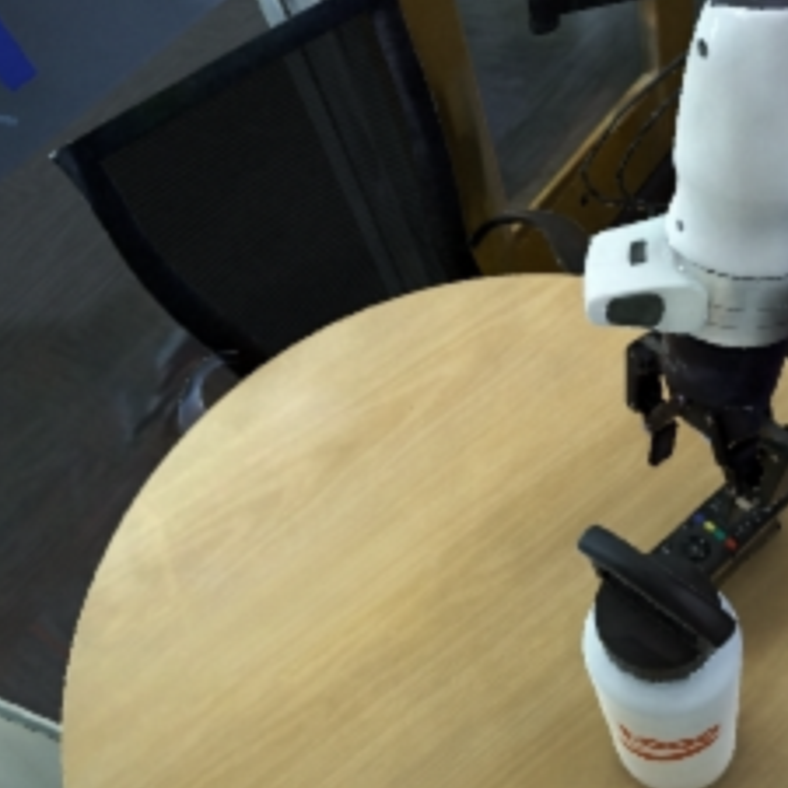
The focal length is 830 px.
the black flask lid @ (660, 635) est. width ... 6.4 cm
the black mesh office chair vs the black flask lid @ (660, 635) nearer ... the black flask lid
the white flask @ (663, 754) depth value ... 52.4 cm
